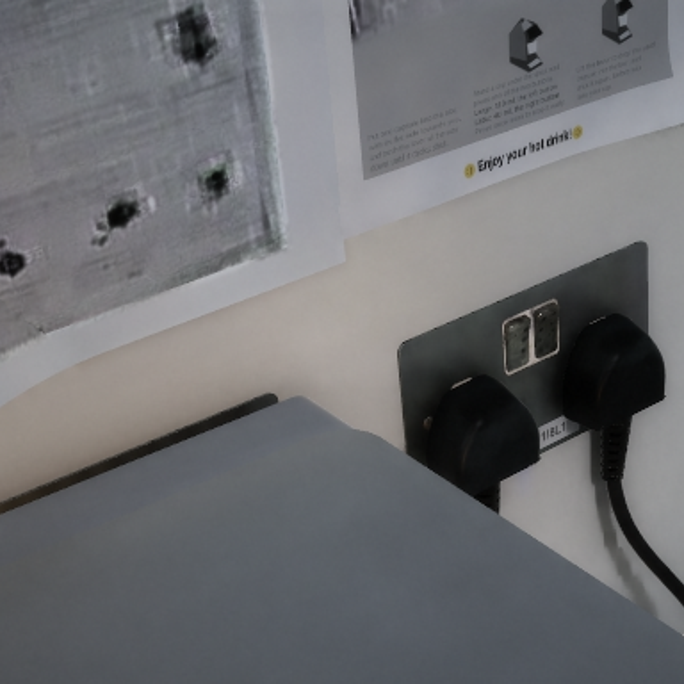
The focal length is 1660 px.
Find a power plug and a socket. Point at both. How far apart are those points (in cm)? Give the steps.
Power plug: pixel (617, 369), depth ~ 74.7 cm
Socket: pixel (472, 341), depth ~ 71.9 cm
Difference in the image plane ~ 6.8 cm
Depth difference = 74.7 - 71.9 = 2.8 cm
Distance = sqrt(difference in the image plane**2 + depth difference**2) = sqrt(6.8**2 + 2.8**2) = 7.4 cm
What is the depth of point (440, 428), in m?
0.714
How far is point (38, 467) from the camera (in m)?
0.607
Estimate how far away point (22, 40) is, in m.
0.546
